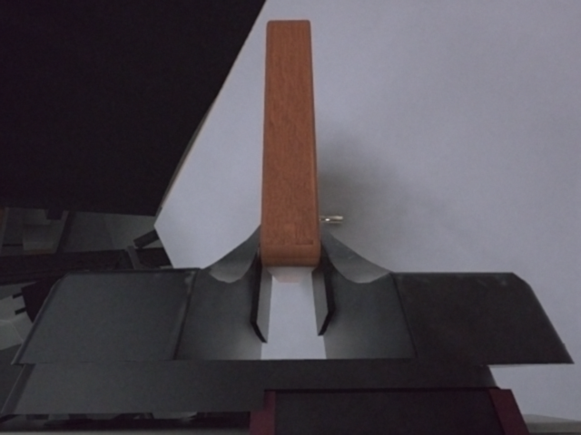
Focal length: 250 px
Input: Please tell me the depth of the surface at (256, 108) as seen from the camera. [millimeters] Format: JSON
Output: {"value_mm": 323}
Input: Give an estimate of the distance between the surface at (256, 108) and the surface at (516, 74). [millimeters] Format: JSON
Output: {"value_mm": 257}
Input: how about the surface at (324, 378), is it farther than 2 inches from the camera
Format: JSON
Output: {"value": false}
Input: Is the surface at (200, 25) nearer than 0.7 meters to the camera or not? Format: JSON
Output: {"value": false}
